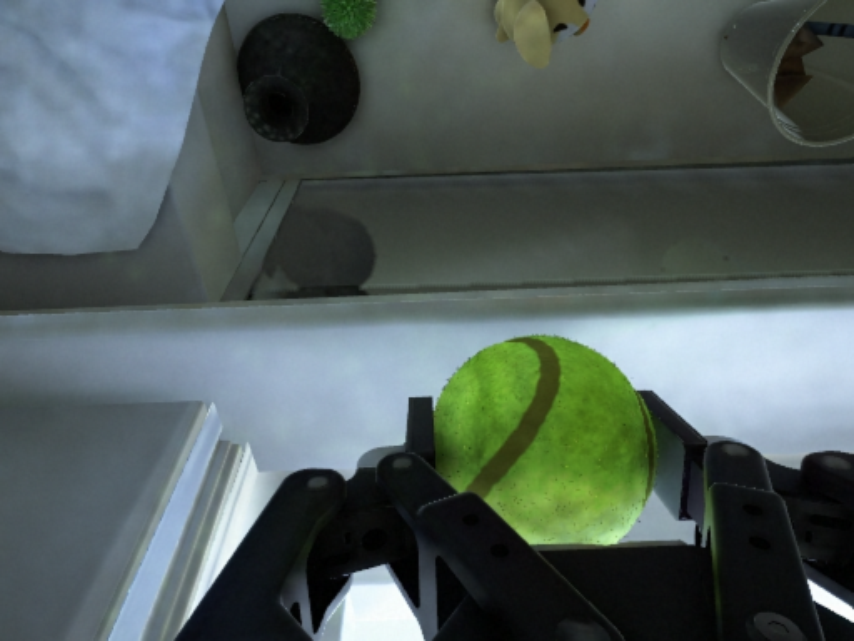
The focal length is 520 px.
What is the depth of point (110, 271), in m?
0.265
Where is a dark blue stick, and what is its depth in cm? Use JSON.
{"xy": [821, 29], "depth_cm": 35.0}
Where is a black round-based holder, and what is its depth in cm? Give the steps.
Position in the image: (282, 55)
Edges: (238, 79), (359, 79)
Apparent size = 359 − 238 = 121 px
True size ≈ 9.3 cm
Distance = focal length × true size ÷ apparent size = 520 × 9.3 ÷ 121 = 40.0 cm
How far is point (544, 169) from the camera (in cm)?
44.2
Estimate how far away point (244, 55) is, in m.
0.393
